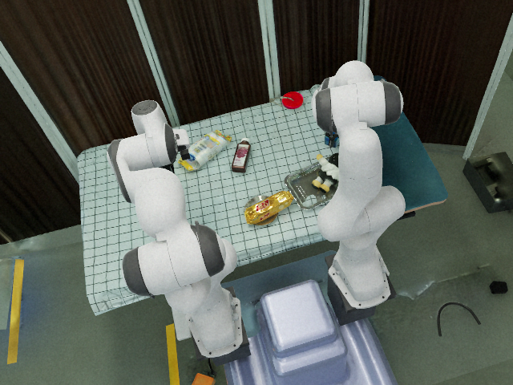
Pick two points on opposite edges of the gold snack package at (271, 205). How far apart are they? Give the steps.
True size ≈ 19.3 cm
Edge pixels: (245, 219), (292, 195)
Size in the image = √((292 - 245)² + (219 - 195)²) = 53 px
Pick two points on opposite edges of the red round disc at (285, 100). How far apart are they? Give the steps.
True size ≈ 14.7 cm
Edge pixels: (269, 100), (302, 100)
Size in the image = 302 - 269 = 33 px
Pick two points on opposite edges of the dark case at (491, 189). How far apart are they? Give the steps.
True size ≈ 31.1 cm
Edge pixels: (485, 154), (495, 212)
Size in the image = √((495 - 485)² + (212 - 154)²) = 59 px
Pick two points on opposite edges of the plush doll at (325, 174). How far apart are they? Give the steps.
True size ≈ 13.5 cm
Edge pixels: (325, 158), (325, 193)
Size in the image = 193 - 158 = 35 px
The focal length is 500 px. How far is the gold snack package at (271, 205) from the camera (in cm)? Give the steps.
Depth = focal length · true size / size in the image = 500 · 19.3 / 53 = 182.1 cm
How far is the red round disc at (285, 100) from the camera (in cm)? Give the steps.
Depth = focal length · true size / size in the image = 500 · 14.7 / 33 = 222.7 cm
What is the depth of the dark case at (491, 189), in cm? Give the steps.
Depth = focal length · true size / size in the image = 500 · 31.1 / 59 = 263.6 cm
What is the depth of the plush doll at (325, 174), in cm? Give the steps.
Depth = focal length · true size / size in the image = 500 · 13.5 / 35 = 192.9 cm
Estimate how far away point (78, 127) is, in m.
2.03
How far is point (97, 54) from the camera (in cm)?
185.9
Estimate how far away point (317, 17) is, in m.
2.00
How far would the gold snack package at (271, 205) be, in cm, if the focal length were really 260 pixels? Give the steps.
Depth = focal length · true size / size in the image = 260 · 19.3 / 53 = 94.7 cm
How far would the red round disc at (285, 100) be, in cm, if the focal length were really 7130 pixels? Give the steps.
Depth = focal length · true size / size in the image = 7130 · 14.7 / 33 = 3176.1 cm
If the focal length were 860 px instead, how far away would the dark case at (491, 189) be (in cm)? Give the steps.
Depth = focal length · true size / size in the image = 860 · 31.1 / 59 = 453.3 cm
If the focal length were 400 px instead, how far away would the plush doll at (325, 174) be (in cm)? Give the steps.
Depth = focal length · true size / size in the image = 400 · 13.5 / 35 = 154.3 cm
